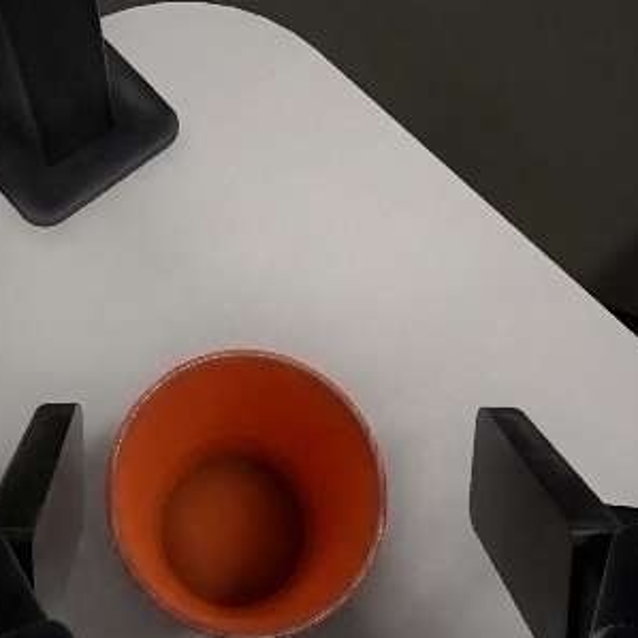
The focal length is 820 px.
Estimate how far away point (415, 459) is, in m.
0.17
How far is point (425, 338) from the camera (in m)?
0.19
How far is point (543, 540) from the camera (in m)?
0.11
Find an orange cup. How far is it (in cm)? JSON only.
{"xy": [297, 498], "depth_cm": 16.7}
